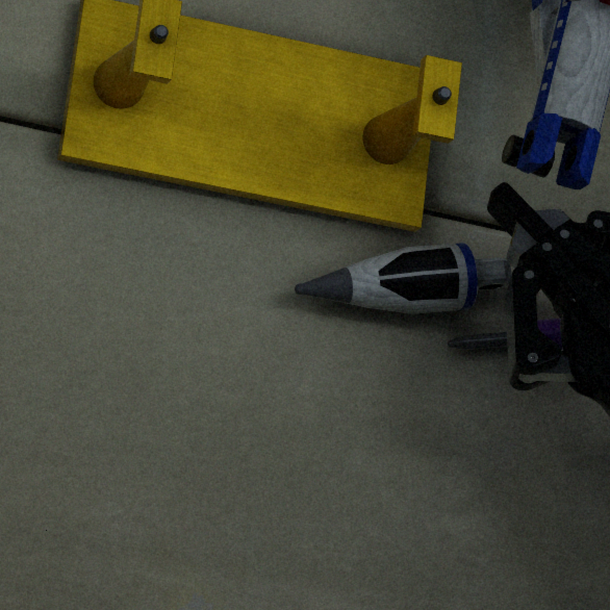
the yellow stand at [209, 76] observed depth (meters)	1.38
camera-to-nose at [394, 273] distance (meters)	1.37
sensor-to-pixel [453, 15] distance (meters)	1.45
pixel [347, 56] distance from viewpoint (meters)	1.41
